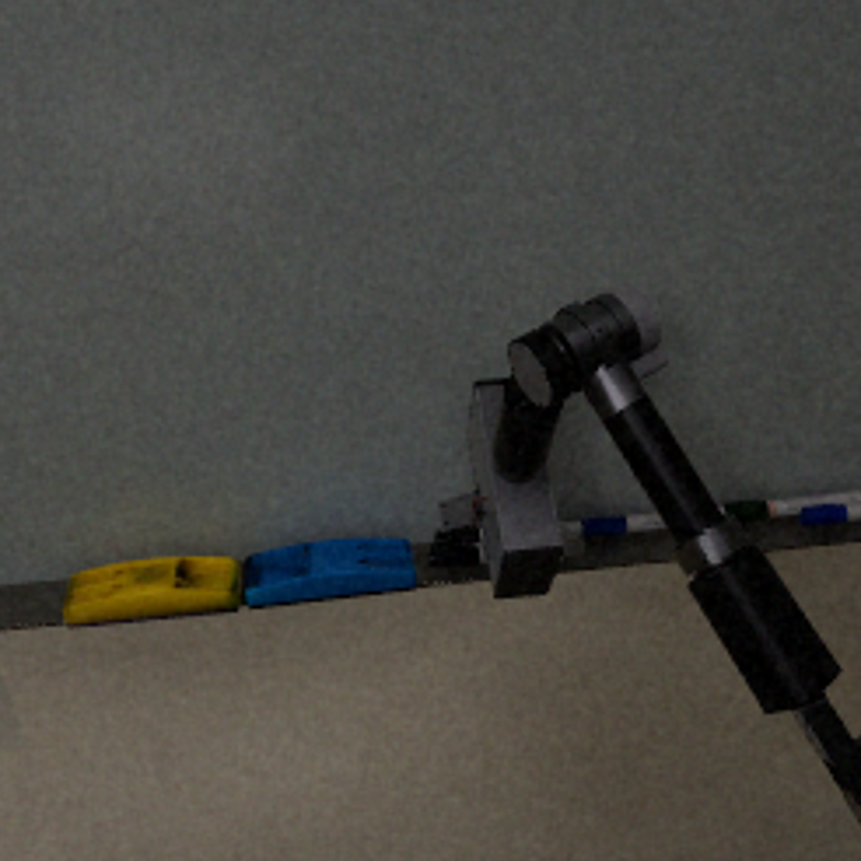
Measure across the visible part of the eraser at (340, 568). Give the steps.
Real size: about 14.9 cm
Edges: (245, 580), (412, 560)
Size in pixels = sqrt((412 - 245)^2 + (580 - 560)^2) = 168 px
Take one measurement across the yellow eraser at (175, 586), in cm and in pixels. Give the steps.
Real size: about 15.2 cm
Edges: (63, 598), (241, 580)
Size in pixels = sqrt((241 - 63)^2 + (598 - 580)^2) = 179 px
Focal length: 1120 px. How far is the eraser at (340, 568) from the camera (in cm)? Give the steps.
Distance = focal length * real size / size in pixels = 1120 * 14.9 / 168 = 99.3 cm
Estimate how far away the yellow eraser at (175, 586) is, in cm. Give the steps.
Distance = focal length * real size / size in pixels = 1120 * 15.2 / 179 = 95.1 cm
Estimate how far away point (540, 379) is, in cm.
71.8
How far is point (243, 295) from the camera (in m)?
0.85
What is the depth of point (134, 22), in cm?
71.7
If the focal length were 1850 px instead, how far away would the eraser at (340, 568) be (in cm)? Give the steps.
Distance = focal length * real size / size in pixels = 1850 * 14.9 / 168 = 164.1 cm
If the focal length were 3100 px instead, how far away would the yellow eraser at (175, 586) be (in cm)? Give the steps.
Distance = focal length * real size / size in pixels = 3100 * 15.2 / 179 = 263.2 cm
